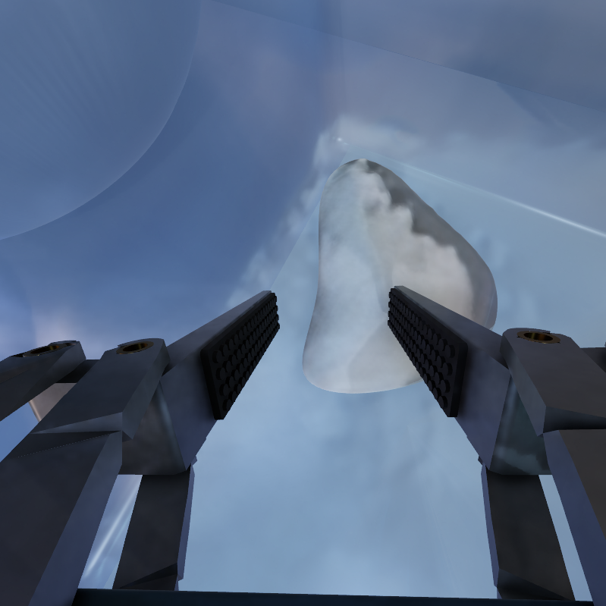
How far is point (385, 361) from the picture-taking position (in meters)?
0.134

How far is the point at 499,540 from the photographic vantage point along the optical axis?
3.2 centimetres

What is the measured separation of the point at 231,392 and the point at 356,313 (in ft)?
0.291

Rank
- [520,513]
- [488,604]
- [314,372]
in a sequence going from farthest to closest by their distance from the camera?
[314,372], [520,513], [488,604]

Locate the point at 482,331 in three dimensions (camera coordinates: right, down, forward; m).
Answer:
(0.044, 0.007, 0.057)

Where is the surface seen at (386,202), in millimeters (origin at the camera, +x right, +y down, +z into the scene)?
(55, -60, 160)

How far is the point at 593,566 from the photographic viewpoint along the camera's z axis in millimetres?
12

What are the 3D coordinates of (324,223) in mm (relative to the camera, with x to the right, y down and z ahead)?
(17, -49, 168)

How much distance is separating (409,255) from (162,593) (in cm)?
15.7

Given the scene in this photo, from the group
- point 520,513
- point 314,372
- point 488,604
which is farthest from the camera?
point 314,372

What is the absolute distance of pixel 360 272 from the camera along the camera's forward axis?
149mm

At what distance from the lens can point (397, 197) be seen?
0.542ft

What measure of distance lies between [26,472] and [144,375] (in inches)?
0.66

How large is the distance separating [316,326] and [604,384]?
0.123 meters

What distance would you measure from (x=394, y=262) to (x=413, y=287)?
0.73 inches

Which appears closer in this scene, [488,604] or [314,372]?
[488,604]

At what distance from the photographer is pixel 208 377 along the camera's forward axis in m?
0.062

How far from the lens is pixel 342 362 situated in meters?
0.136

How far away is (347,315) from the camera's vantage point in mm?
141

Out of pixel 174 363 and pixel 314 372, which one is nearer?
pixel 174 363

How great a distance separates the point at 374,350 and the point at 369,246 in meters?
0.062

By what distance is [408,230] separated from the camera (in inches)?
5.98
